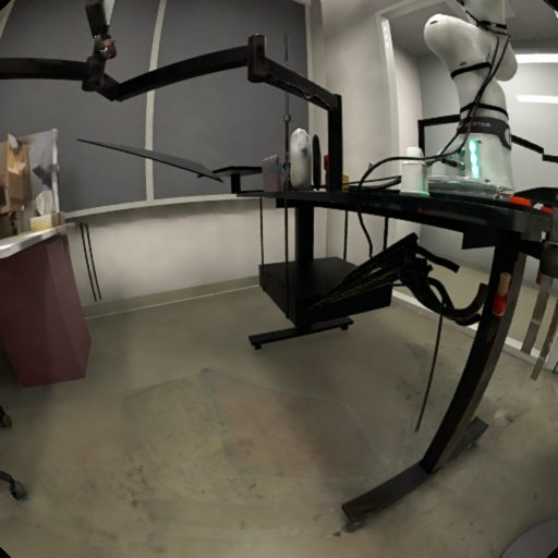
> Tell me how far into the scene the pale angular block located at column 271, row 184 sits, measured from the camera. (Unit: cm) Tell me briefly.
66.8cm or so.
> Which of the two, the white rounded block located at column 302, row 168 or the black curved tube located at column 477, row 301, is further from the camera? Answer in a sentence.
The white rounded block is farther.
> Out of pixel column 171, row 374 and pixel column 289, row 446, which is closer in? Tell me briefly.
Pixel column 289, row 446, by the look of it.
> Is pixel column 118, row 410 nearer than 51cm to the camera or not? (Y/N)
N.
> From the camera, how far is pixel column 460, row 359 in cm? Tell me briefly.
118.0cm from the camera.
